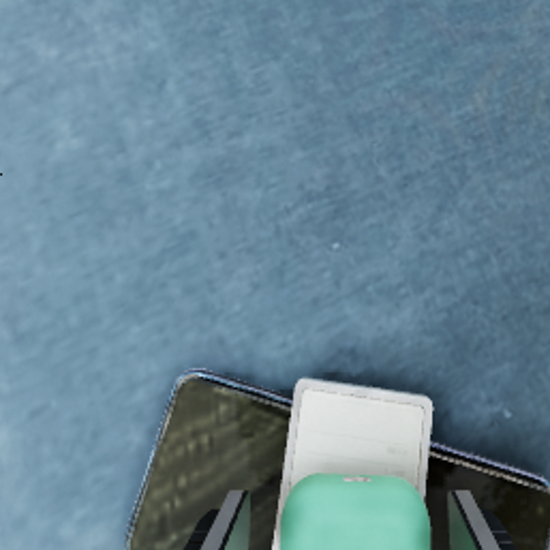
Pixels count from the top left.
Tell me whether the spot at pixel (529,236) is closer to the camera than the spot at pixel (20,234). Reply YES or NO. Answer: YES.
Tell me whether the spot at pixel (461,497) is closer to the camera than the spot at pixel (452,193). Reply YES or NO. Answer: YES.
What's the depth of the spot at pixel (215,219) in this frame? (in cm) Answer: 18.3 cm.
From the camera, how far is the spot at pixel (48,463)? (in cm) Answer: 20.5 cm.
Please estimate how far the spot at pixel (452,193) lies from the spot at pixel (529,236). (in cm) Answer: 4.0 cm.
